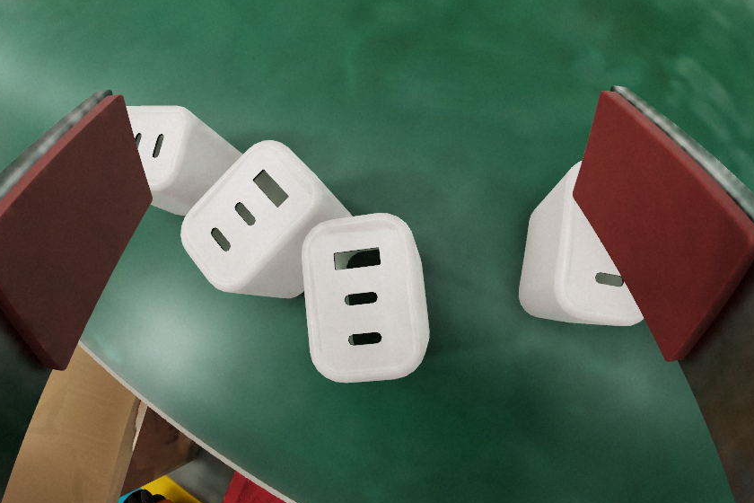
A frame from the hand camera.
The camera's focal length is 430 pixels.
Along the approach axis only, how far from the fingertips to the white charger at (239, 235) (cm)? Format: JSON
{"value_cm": 2.4}
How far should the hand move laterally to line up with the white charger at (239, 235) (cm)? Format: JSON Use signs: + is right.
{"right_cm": -3.3}
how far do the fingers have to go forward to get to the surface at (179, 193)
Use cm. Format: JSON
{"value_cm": 4.5}
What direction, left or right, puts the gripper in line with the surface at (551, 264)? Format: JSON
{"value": "right"}
